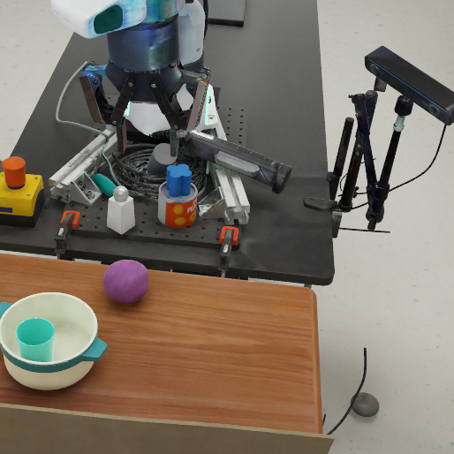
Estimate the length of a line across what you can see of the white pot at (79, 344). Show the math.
Actual size ≈ 12.2 cm
Edge pixels: (2, 353), (97, 327)
Size in the image = sqrt((97 - 2)^2 + (353 - 327)^2) = 98 px
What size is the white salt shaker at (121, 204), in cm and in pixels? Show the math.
Actual size ≈ 8.3 cm
Edge pixels: (121, 185), (121, 234)
Size in the image = 234 - 185 = 49 px
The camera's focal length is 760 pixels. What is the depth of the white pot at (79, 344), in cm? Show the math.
Distance = focal length * actual size / size in the image = 760 * 12.2 / 98 = 94.6 cm
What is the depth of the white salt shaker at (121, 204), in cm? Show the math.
Distance = focal length * actual size / size in the image = 760 * 8.3 / 49 = 128.7 cm
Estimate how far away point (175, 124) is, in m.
0.842
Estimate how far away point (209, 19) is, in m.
1.923
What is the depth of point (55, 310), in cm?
103.3
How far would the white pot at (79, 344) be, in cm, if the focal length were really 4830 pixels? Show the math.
Distance = focal length * actual size / size in the image = 4830 * 12.2 / 98 = 601.3 cm
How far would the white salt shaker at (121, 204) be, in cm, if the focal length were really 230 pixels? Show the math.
Distance = focal length * actual size / size in the image = 230 * 8.3 / 49 = 39.0 cm
